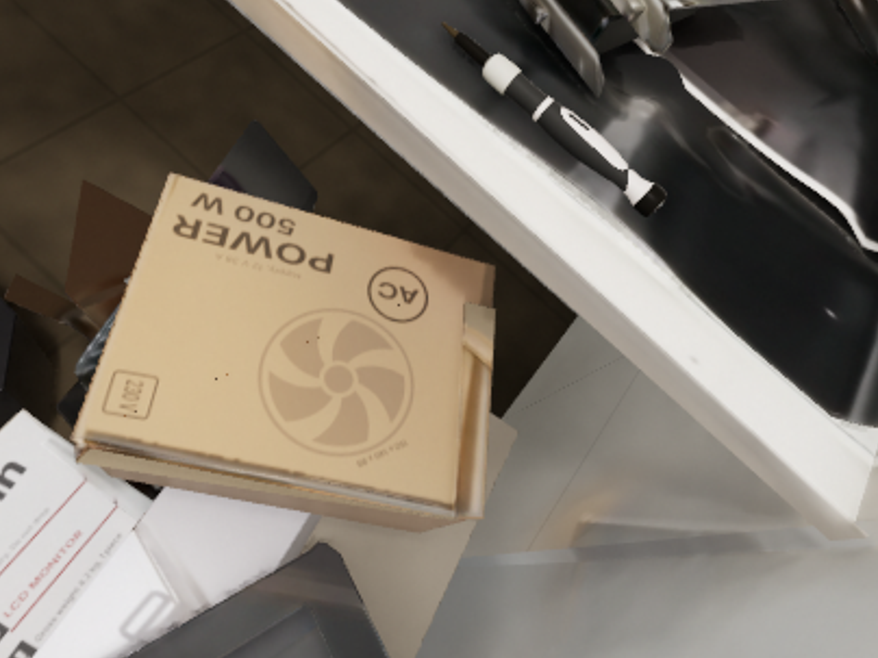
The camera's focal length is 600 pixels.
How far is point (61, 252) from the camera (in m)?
0.94
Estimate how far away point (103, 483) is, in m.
0.53
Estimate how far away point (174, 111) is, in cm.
110.7
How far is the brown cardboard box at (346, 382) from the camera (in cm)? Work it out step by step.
Real span ≈ 23.2 cm
Endpoints: (115, 317), (488, 423)
Span in pixels = √((488 − 115)² + (423 − 317)²) = 388 px
Distance = focal length × real span ÷ span in pixels = 600 × 23.2 ÷ 388 = 35.9 cm
